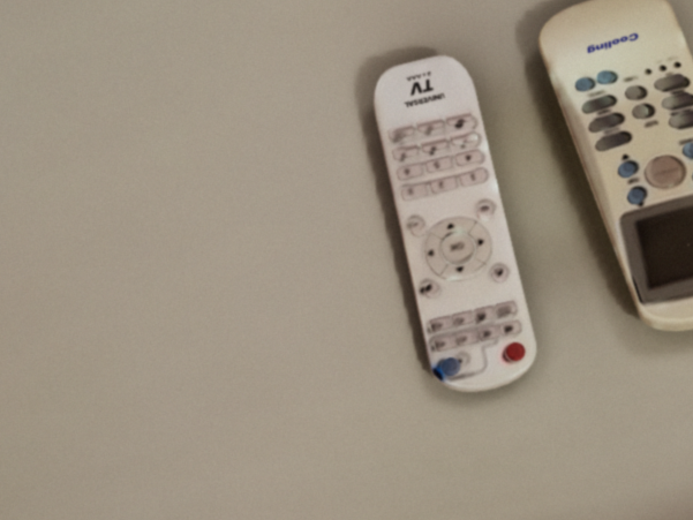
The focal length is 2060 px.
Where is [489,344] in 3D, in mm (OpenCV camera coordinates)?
(59, 35, 852)

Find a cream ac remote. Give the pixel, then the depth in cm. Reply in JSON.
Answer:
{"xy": [635, 118], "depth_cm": 86.4}

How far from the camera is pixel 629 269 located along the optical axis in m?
0.840

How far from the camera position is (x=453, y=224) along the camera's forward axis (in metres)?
0.872

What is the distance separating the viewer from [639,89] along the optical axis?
86.8 centimetres

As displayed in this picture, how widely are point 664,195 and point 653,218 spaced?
1.1 centimetres

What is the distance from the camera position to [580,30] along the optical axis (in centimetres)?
89.2

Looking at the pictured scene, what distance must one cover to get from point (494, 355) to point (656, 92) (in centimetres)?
13.2

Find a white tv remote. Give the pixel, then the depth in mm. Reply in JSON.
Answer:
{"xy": [423, 170], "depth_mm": 884}

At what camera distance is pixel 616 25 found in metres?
0.889

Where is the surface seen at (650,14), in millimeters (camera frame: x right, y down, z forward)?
(132, -106, 889)

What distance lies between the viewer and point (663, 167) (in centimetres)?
85.1

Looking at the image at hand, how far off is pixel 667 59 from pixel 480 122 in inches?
3.30

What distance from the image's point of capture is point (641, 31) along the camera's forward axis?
88.5 cm

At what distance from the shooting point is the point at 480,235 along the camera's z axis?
86.8cm
